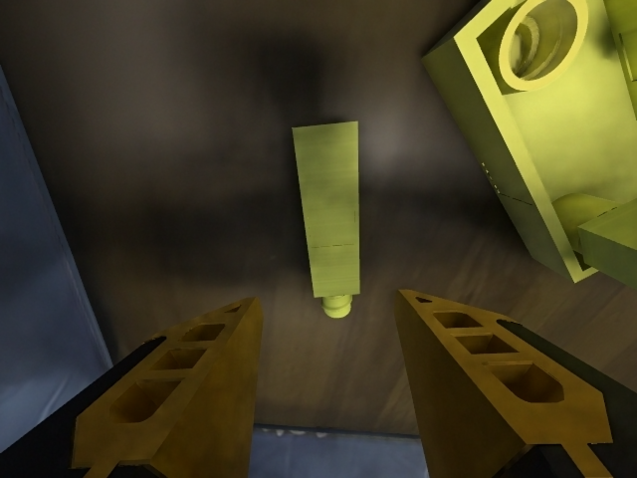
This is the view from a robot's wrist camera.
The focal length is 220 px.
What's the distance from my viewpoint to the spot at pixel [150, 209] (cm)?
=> 14.7 cm
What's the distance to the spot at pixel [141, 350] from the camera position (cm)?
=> 6.0 cm
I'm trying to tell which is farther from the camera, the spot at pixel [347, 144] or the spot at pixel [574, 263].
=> The spot at pixel [574, 263]
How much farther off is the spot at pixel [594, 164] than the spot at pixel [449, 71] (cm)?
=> 3.1 cm
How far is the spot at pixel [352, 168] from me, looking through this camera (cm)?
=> 10.8 cm
